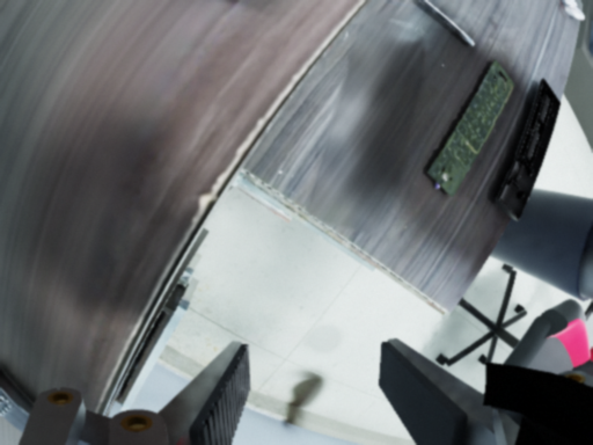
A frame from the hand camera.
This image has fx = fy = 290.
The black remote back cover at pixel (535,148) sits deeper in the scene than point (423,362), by 16.4 centimeters.
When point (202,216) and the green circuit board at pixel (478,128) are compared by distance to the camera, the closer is point (202,216).
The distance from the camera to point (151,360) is 60.9 centimeters.
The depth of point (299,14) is 10.2 centimeters.
